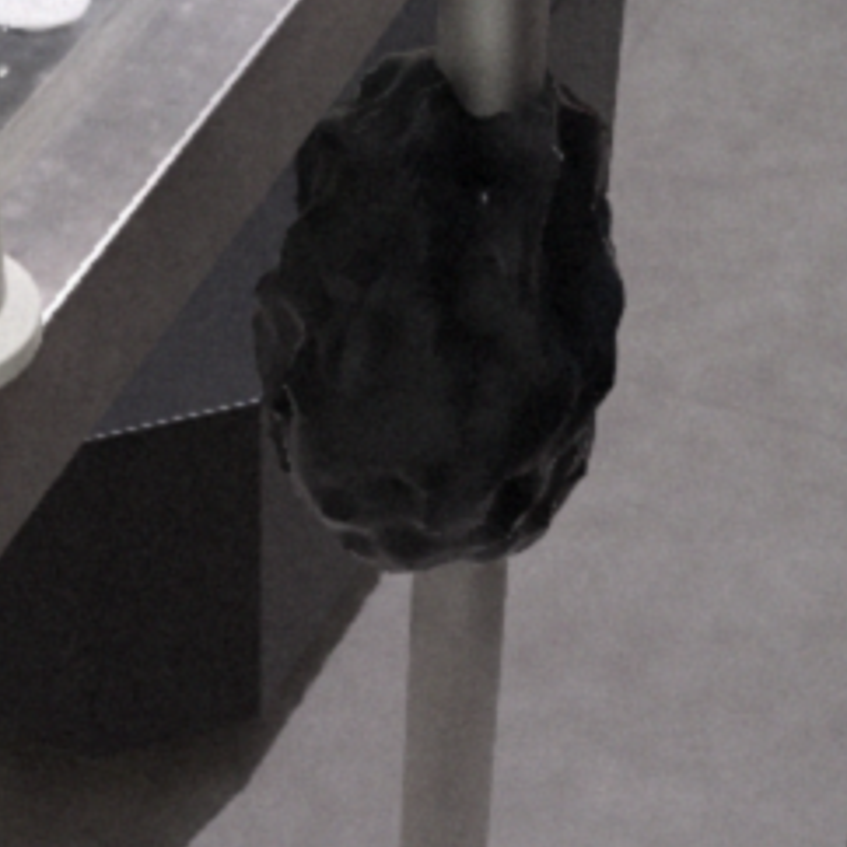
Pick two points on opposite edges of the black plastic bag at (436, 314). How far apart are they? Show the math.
Physical size ~ 12.8 cm
Edge pixels: (261, 276), (615, 354)
Size in pixels = sqrt((615 - 261)**2 + (354 - 276)**2) = 362 px
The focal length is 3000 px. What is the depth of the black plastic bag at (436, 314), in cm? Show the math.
Distance from the camera = focal length * physical size / size in pixels = 3000 * 12.8 / 362 = 106.1 cm
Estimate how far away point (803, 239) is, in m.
1.87
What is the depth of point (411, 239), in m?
1.01
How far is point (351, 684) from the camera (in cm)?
156.9
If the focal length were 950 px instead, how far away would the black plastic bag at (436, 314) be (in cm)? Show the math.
Distance from the camera = focal length * physical size / size in pixels = 950 * 12.8 / 362 = 33.6 cm
